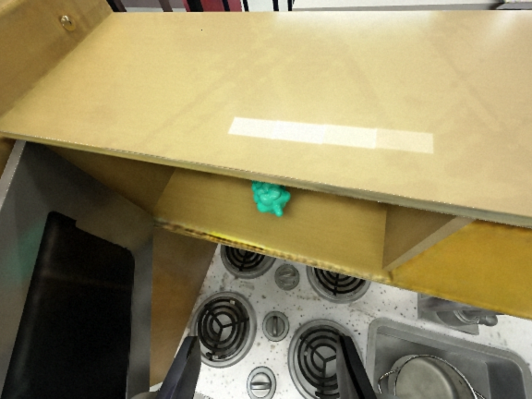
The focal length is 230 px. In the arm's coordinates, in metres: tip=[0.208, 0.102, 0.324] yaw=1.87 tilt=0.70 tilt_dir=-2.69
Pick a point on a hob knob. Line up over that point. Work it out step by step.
Hob knob: pixel (260, 380)
Going straight down, the gripper lands at: (296, 324)
Offset right in the image ≈ -0.066 m
Offset up in the image ≈ -0.085 m
Image right, in the arm's axes = (cos(yaw), sin(yaw)) = (cos(1.87), sin(1.87)) = (-0.295, 0.956)
Image up, in the arm's axes = (-sin(yaw), cos(yaw)) = (-0.956, -0.295)
Move = offset right * image right + offset up * image up = -0.066 * (-0.295, 0.956) + (-0.085) * (-0.956, -0.295) = (0.101, -0.038) m
Target = tip + move = (0.208, 0.102) + (0.101, -0.038) = (0.309, 0.064) m
Length of the move = sqrt(0.101^2 + (-0.038)^2) = 0.108 m
Lined up before moving (within 0.02 m)? 0.108 >= 0.02, so no
